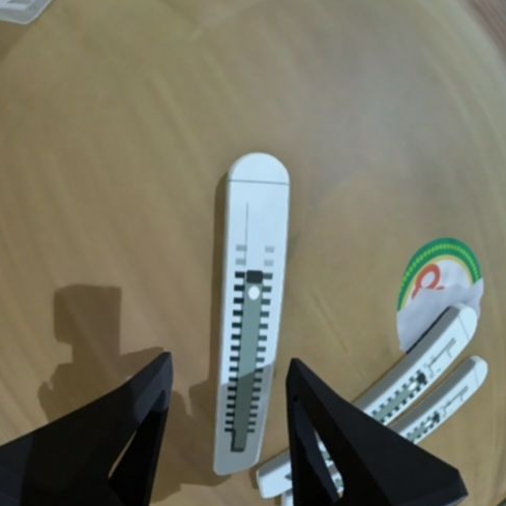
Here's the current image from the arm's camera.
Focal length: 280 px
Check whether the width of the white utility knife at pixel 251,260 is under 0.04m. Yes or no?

Yes.

